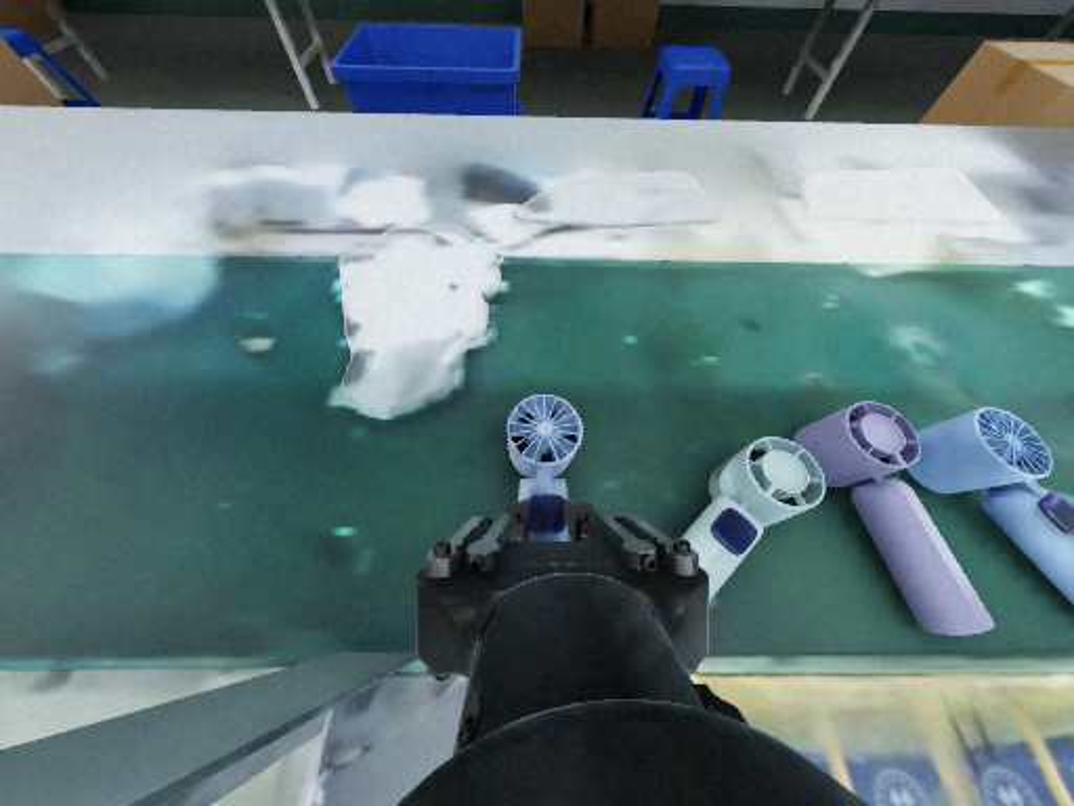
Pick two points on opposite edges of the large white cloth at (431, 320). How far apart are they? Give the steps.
Physical size ≈ 14.8 cm
Edges: (344, 320), (488, 320)
Apparent size = 488 − 344 = 144 px
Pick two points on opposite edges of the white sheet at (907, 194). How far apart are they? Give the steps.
Physical size ≈ 25.7 cm
Edges: (801, 192), (983, 196)
Apparent size = √((983 − 801)² + (196 − 192)²) = 182 px
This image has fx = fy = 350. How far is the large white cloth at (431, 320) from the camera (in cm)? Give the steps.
Distance from the camera = focal length × physical size / apparent size = 350 × 14.8 / 144 = 36.0 cm
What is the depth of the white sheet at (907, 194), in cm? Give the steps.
Distance from the camera = focal length × physical size / apparent size = 350 × 25.7 / 182 = 49.4 cm
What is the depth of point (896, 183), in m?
0.515
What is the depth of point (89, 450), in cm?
29.4
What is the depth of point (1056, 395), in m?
0.342
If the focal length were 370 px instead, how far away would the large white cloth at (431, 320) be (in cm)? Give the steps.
Distance from the camera = focal length × physical size / apparent size = 370 × 14.8 / 144 = 38.0 cm
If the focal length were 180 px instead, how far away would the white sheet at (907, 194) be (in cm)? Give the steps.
Distance from the camera = focal length × physical size / apparent size = 180 × 25.7 / 182 = 25.4 cm
